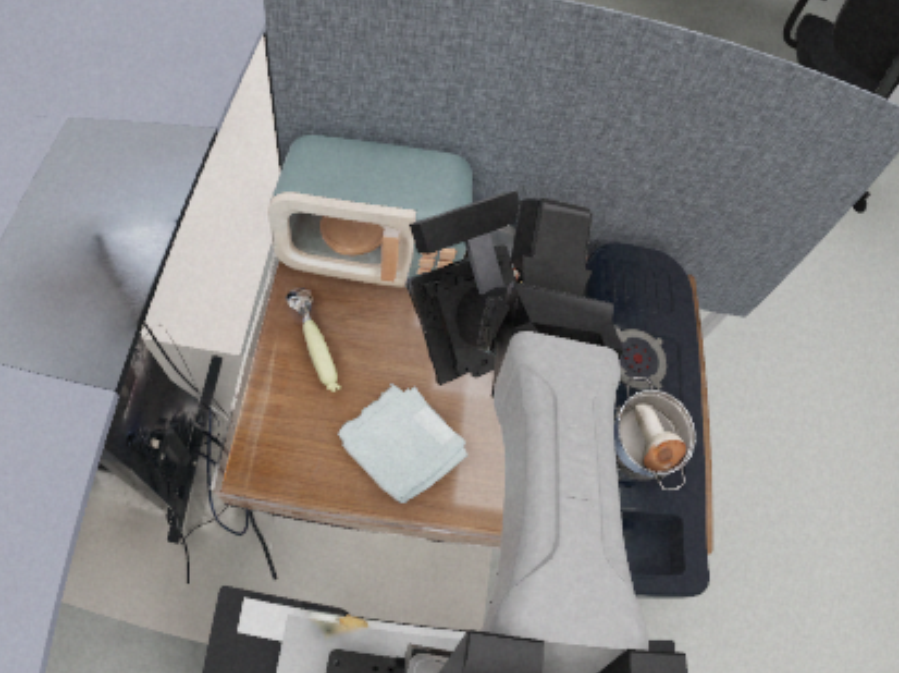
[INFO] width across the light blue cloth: 118 mm
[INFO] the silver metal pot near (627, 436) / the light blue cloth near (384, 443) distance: 282 mm
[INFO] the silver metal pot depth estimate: 661 mm
